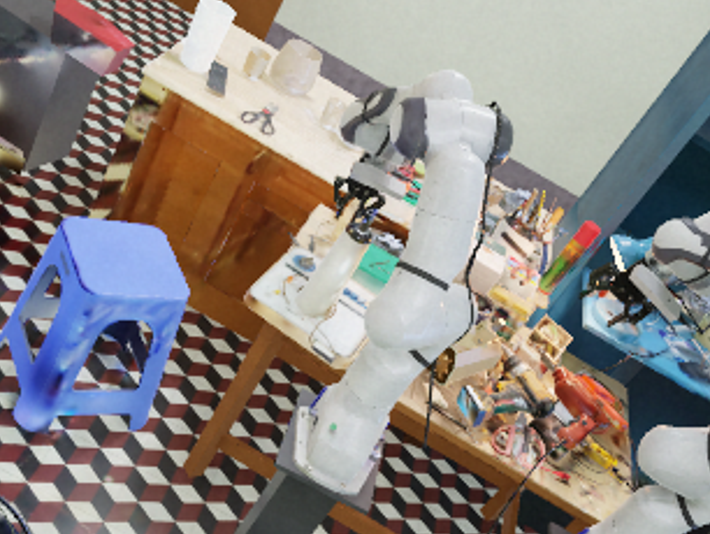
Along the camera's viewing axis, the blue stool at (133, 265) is 2.2 m out.
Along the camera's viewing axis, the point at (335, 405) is 1.7 m out.
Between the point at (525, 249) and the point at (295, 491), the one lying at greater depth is the point at (525, 249).
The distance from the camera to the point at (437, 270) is 1.6 m.
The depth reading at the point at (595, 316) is 2.3 m.
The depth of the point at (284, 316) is 2.0 m.
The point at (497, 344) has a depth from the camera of 2.1 m.
